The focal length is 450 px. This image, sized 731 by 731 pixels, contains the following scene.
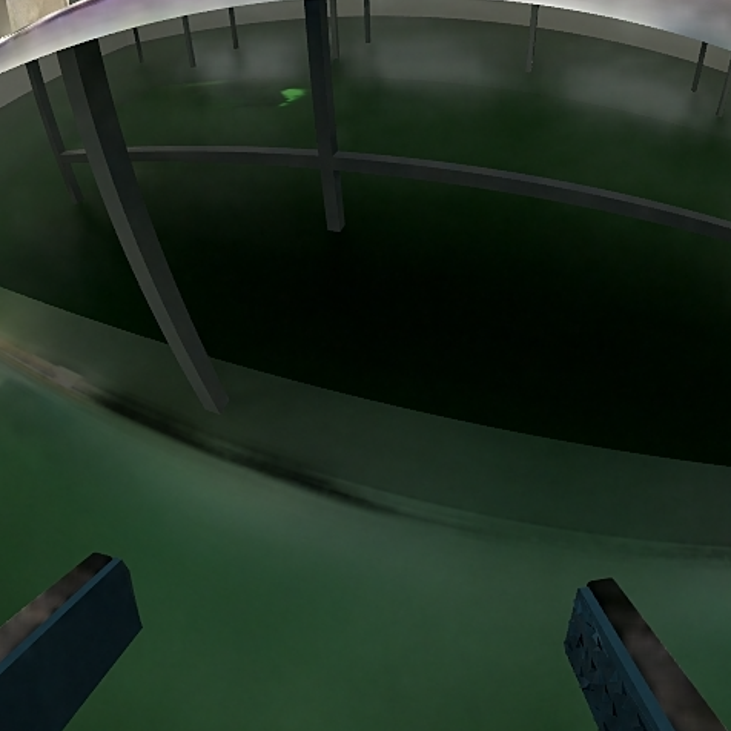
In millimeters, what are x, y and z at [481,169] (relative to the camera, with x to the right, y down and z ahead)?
(283, -483, 1018)

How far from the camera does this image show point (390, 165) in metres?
1.070

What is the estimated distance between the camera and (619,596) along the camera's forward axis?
0.069 metres

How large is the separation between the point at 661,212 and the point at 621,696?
1.153 m

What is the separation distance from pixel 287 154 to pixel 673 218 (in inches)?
40.83

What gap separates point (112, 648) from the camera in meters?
0.075

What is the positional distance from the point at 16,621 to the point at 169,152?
153.0cm

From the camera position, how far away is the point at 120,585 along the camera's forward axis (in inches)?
3.25

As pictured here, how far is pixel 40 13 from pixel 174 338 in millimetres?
613

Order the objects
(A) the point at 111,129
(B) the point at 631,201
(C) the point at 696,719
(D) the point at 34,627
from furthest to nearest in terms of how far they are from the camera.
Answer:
(B) the point at 631,201
(A) the point at 111,129
(D) the point at 34,627
(C) the point at 696,719

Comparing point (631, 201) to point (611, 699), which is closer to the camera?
point (611, 699)

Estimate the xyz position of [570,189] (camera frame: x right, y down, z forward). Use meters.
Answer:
(0.488, -0.416, 0.944)

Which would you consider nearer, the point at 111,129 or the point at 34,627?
the point at 34,627

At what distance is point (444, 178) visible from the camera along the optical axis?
1.049 metres

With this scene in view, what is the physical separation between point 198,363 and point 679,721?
83.9cm

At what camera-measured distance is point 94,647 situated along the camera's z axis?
0.069 meters

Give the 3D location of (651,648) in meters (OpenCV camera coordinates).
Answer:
(0.044, 0.048, 0.053)

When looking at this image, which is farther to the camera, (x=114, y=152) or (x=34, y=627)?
(x=114, y=152)

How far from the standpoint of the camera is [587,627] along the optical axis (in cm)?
6.7

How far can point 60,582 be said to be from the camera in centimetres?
7.2

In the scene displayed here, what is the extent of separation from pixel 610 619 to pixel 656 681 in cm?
1.8

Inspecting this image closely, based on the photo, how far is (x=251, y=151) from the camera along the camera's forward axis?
1.183 metres

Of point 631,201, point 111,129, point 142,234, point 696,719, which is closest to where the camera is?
point 696,719
